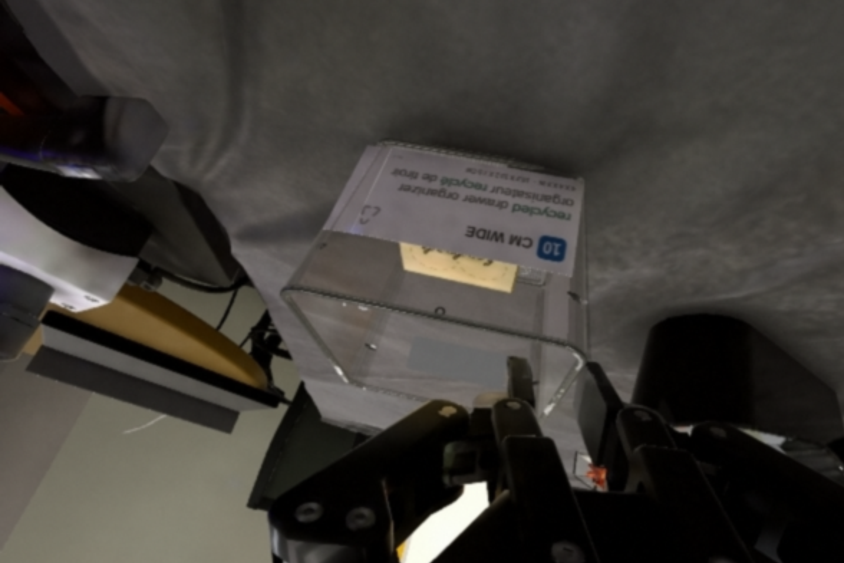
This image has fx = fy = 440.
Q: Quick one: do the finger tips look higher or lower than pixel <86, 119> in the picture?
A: Lower.
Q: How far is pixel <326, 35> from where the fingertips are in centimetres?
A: 14.3 cm.
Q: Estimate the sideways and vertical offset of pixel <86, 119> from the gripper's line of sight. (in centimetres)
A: Left by 17.8 cm / up by 9.6 cm.
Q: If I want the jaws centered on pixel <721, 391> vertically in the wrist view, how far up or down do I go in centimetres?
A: Down by 1.8 cm.
